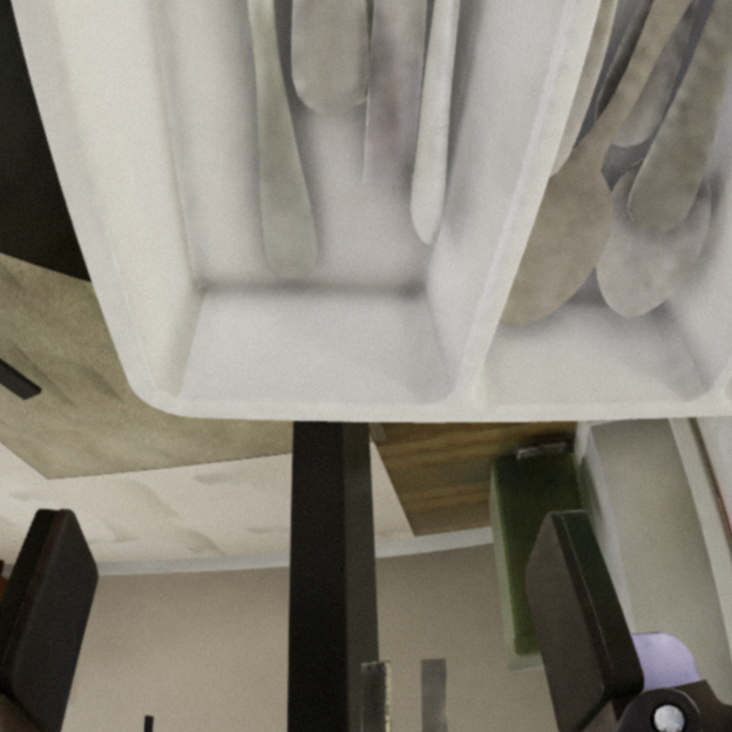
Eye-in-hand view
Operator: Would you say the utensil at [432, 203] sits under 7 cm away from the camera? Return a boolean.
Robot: False
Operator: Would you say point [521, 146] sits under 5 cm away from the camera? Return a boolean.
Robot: False
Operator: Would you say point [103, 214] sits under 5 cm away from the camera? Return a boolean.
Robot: False
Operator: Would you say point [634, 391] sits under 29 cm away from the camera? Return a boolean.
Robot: True
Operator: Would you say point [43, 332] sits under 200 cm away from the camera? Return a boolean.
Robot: True
